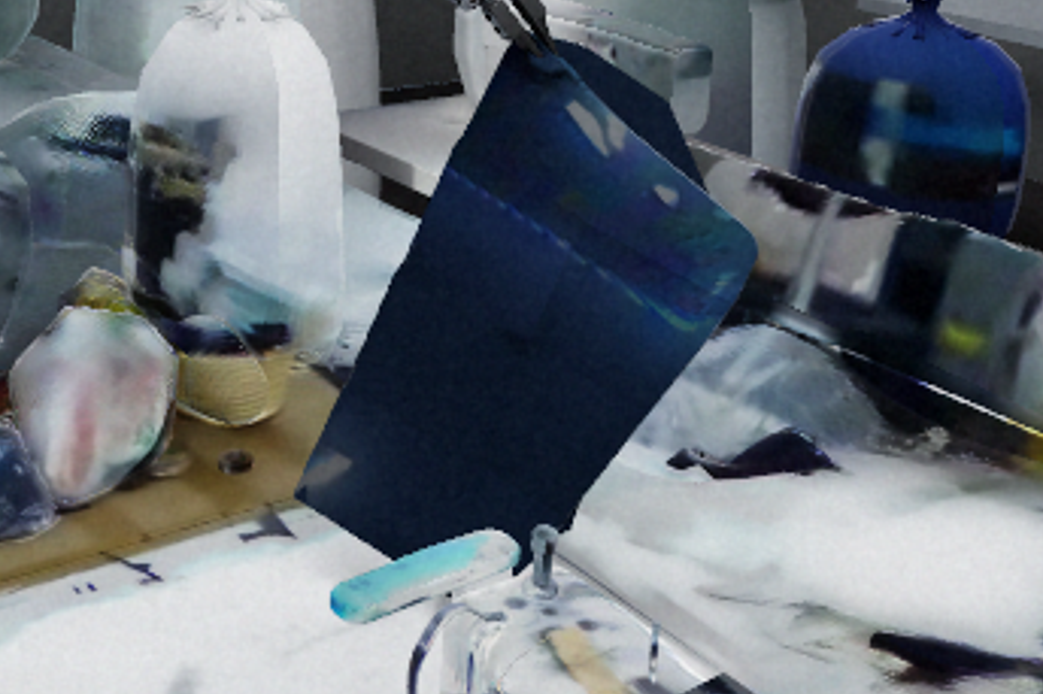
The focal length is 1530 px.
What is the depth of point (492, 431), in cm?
110.8
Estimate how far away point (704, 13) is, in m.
2.958
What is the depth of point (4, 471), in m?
1.258
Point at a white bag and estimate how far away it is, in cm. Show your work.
Location: (219, 107)
Edge pixels: (131, 140), (338, 140)
Size in the image = 338 − 131 = 207 px
Actual size ≈ 22.1 cm
Depth = focal length × actual size ÷ size in the image = 1530 × 22.1 ÷ 207 = 163.3 cm
